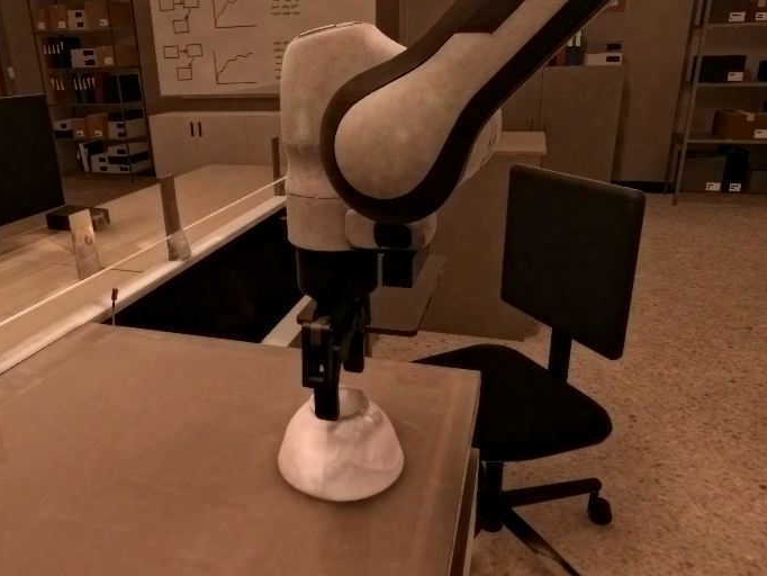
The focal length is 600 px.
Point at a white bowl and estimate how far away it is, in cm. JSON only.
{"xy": [358, 466], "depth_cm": 56.7}
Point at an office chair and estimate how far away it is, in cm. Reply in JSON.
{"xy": [551, 281], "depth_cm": 144.8}
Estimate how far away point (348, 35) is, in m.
0.455
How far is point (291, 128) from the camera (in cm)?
48.6
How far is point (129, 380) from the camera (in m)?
0.797
